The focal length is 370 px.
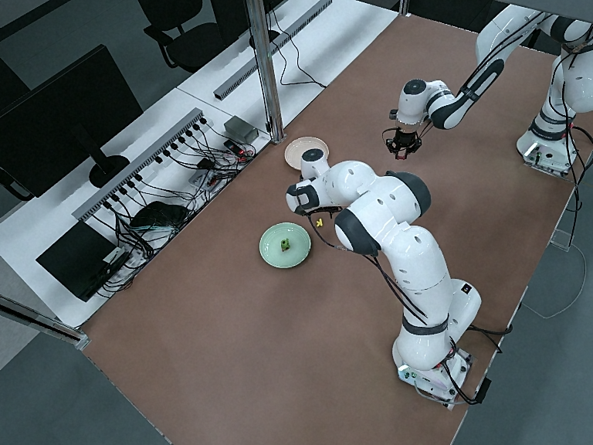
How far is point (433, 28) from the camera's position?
6.926 feet

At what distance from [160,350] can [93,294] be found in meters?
0.38

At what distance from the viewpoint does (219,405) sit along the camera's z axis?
1.17 metres

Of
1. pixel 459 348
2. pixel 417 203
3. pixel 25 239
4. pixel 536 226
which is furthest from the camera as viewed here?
pixel 25 239

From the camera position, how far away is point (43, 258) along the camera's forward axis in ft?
4.82

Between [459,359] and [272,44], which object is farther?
[272,44]

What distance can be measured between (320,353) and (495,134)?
123.4 cm

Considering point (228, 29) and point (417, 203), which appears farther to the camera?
point (228, 29)

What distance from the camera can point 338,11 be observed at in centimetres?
231.9

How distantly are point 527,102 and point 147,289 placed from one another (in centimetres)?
188.2

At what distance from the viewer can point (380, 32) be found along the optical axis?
2.16 m

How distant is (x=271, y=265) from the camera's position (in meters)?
1.41

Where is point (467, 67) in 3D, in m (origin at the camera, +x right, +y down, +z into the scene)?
(0.885, -0.801, 1.908)

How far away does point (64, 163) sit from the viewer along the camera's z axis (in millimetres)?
1569

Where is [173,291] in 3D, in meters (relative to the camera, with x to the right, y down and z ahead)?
(-0.465, 0.261, 1.393)

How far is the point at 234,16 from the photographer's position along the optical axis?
1.95 meters

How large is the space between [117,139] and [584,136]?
7.164 ft
